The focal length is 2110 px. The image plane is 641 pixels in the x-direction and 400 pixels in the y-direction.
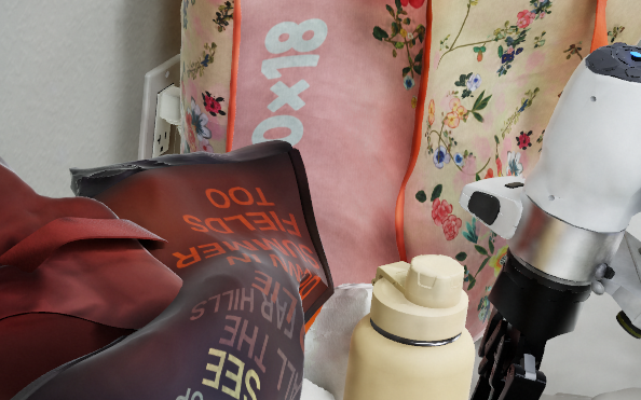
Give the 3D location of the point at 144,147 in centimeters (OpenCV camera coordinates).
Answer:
(-16.4, -4.9, 195.8)

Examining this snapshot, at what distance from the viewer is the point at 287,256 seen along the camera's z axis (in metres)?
1.595

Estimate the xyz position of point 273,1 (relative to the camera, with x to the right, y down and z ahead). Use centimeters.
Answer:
(-4.1, -17.3, 183.8)

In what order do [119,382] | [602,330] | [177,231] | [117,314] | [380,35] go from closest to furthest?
[119,382] → [117,314] → [177,231] → [380,35] → [602,330]

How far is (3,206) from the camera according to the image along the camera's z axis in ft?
4.954

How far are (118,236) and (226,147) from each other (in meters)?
0.380

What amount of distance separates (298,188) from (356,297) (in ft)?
0.323

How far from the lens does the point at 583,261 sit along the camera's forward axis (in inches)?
64.53

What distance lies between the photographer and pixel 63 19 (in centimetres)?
174.7

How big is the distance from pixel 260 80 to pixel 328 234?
0.162 meters

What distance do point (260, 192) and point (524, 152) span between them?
1.269 feet

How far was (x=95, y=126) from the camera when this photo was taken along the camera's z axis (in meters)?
1.859

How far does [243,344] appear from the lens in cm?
144.3

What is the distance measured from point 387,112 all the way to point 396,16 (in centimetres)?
8.7

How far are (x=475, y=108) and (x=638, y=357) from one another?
1.009 feet

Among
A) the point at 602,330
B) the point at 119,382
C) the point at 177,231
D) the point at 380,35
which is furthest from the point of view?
the point at 602,330

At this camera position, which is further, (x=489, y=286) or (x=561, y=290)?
(x=489, y=286)

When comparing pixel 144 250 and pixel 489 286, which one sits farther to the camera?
pixel 489 286

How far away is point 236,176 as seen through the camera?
1668 millimetres

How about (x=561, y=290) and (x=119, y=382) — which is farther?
(x=561, y=290)

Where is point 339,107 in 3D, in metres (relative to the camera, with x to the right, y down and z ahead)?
(0.017, -0.083, 1.884)

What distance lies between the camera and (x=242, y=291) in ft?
4.833

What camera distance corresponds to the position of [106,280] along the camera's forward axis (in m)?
1.486
